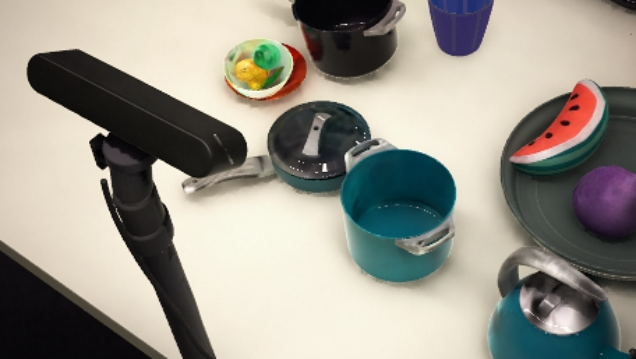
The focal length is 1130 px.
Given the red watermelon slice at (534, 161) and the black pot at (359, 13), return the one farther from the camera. black pot
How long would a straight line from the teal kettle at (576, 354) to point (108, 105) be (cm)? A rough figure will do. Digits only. 49
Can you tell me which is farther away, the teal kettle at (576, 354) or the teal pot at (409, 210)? teal pot
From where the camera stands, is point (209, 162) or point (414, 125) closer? point (209, 162)
